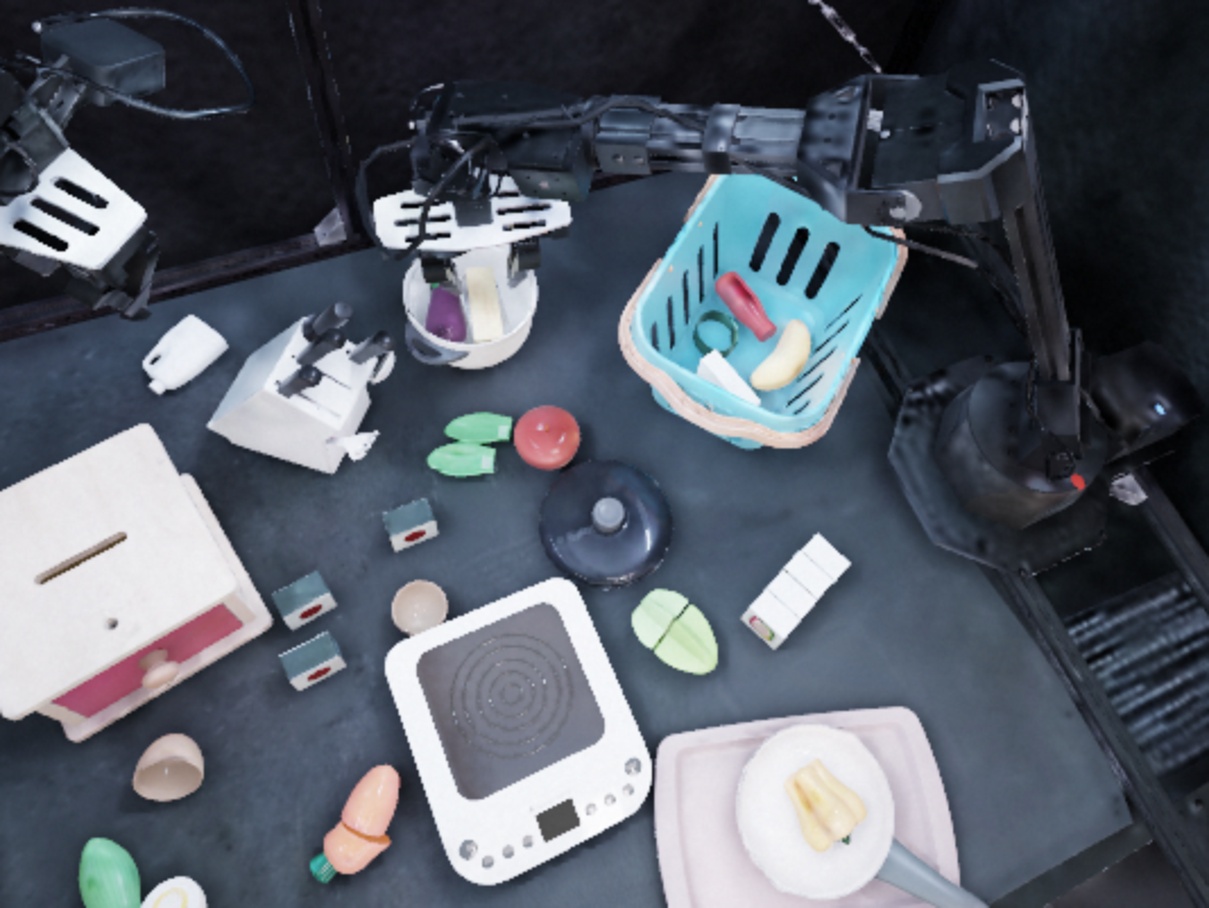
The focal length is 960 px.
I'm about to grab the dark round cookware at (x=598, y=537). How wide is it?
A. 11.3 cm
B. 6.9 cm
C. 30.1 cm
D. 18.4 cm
A

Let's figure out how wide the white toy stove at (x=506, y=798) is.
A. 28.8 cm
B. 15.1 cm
B

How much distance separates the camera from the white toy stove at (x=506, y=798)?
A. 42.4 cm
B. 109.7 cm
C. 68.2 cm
C

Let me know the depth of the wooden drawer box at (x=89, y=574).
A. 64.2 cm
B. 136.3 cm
A

